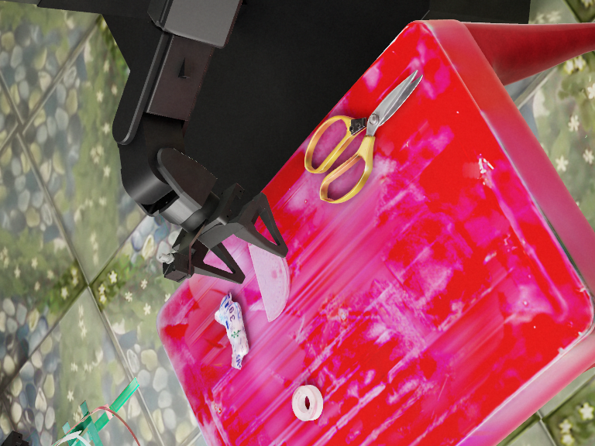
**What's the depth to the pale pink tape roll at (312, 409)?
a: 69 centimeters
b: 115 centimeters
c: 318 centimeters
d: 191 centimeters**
d

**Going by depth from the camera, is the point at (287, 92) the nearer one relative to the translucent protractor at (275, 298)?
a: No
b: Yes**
a

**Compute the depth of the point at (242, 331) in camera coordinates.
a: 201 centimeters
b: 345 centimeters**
a

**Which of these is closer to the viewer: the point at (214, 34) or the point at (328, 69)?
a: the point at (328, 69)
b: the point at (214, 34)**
b

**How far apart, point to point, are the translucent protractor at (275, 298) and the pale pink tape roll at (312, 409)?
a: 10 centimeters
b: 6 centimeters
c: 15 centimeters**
c

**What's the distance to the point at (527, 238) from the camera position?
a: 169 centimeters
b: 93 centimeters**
a

